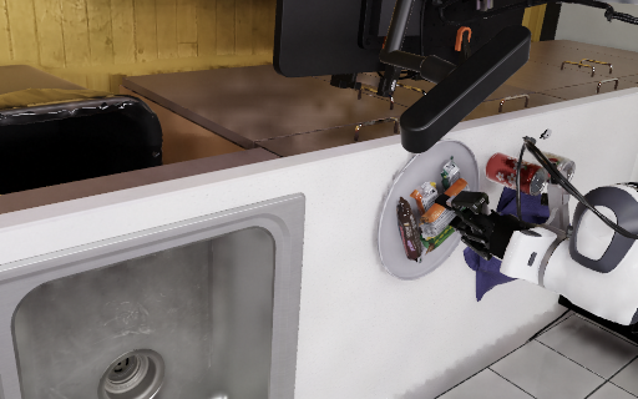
Q1. What is the distance between the orange snack bar at [438, 215] and the spot at [279, 132], measured point to point? In millimetres, please. Answer in a sentence.
A1. The vector from the orange snack bar at [438, 215] to the spot at [279, 132] has a length of 320 millimetres.

Q2. Is the orange snack bar at [438, 215] nearer the camera than the spot at [51, 76] is?
A2. yes

Q3. the depth at the spot at [143, 24]? In millimetres, please. Answer in a sentence.
A3. The spot at [143, 24] appears at a camera distance of 1537 millimetres.

Q4. Length of the straight line joining the dark brown snack bar at [413, 238] and the spot at [153, 69]? In millimetres, please. Answer in a sentence.
A4. The actual distance between the dark brown snack bar at [413, 238] and the spot at [153, 69] is close to 899 millimetres.

